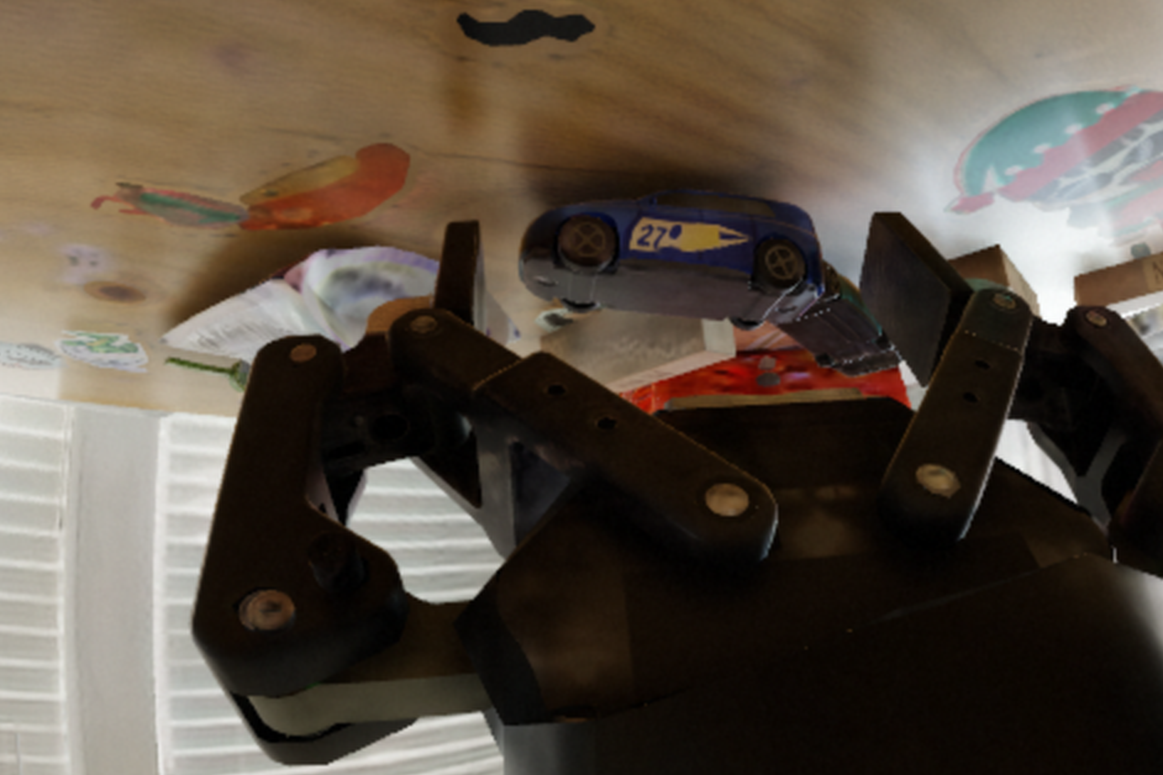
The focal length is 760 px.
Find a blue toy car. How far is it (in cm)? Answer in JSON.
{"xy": [702, 240], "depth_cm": 15.5}
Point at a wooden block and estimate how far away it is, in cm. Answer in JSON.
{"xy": [1129, 285], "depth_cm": 21.8}
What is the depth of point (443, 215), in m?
0.177
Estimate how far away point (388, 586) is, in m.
0.076
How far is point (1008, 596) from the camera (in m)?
0.042
